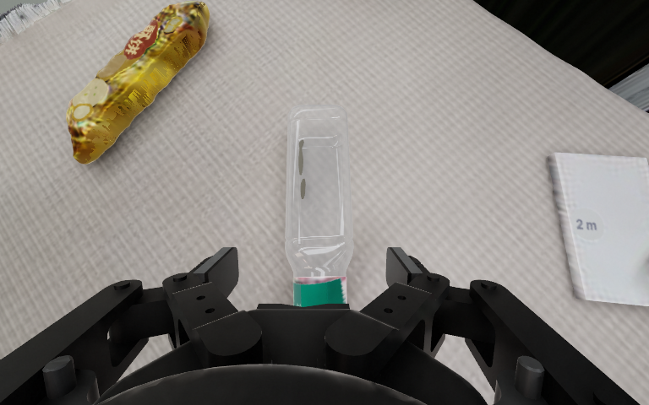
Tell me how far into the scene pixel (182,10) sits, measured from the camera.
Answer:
28.6 centimetres
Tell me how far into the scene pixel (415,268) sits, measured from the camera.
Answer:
11.5 centimetres
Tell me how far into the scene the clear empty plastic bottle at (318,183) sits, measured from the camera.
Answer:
20.8 centimetres
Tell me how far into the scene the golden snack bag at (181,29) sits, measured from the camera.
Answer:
28.2 centimetres
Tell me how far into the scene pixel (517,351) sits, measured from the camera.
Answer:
6.9 centimetres
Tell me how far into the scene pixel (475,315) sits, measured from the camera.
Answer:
9.4 centimetres
